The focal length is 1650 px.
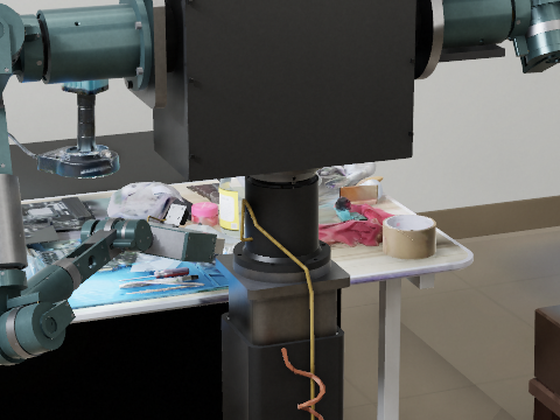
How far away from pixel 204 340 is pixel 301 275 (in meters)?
1.12

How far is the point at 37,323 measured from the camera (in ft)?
6.45

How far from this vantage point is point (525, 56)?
228.0 centimetres

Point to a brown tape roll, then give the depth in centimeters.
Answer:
[411, 231], 270.6 centimeters

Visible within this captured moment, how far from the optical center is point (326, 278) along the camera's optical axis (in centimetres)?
222.0

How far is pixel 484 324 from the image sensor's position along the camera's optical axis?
4.41 m

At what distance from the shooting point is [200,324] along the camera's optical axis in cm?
328.4

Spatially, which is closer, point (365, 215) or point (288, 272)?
point (288, 272)

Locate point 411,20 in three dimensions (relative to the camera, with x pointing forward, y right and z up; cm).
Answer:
(213.6, 17.0, 24.6)

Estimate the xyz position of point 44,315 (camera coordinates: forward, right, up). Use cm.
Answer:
(197.4, -28.2, -12.7)

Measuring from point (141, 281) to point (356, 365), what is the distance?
65.61 inches

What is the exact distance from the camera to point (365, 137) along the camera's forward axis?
2162 mm

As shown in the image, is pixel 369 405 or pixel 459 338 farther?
pixel 459 338

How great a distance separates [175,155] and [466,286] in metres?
2.65

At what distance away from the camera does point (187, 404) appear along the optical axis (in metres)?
3.33

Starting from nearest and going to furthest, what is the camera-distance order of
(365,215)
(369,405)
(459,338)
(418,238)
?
(418,238), (365,215), (369,405), (459,338)

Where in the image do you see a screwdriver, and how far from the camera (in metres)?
(170,272), 2.632 metres

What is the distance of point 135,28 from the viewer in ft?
6.70

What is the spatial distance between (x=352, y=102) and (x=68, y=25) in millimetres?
383
